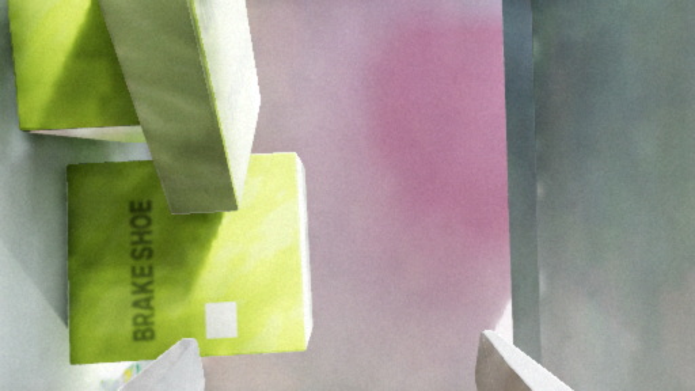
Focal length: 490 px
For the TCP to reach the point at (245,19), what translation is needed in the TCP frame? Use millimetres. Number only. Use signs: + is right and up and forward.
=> [-57, 44, 238]
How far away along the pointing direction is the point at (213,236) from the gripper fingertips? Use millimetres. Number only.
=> 172
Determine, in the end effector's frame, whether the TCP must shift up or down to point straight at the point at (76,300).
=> down
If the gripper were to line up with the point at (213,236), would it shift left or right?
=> left
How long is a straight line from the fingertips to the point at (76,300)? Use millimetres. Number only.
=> 242
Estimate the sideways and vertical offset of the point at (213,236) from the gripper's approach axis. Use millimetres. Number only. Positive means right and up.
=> [-75, -73]
